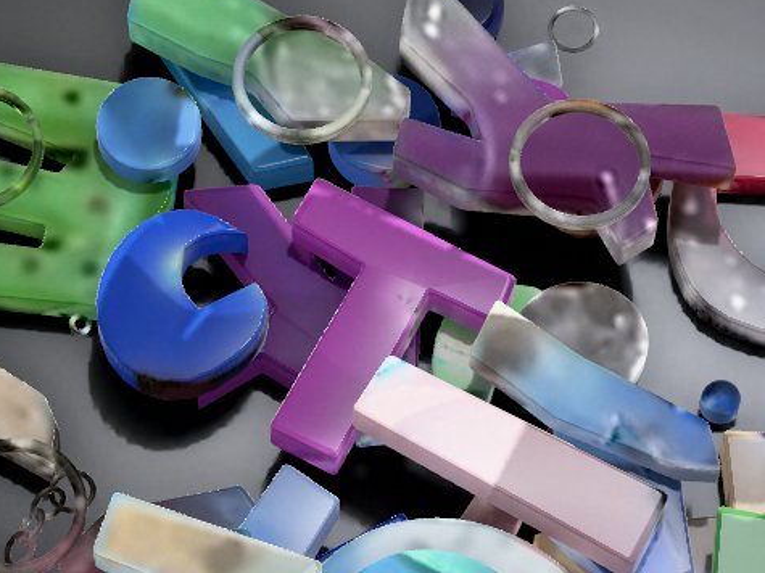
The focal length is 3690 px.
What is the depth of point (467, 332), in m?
0.649
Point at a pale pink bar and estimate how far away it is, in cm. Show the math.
Location: (413, 425)
Edges: (362, 393), (652, 538)
Apparent size = √((652 − 362)² + (538 − 393)²) = 324 px
Physical size ≈ 5.4 cm
Depth = focal length × physical size ÷ apparent size = 3690 × 5.4 ÷ 324 = 61.5 cm
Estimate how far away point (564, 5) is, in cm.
68.7
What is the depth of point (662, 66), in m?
0.681
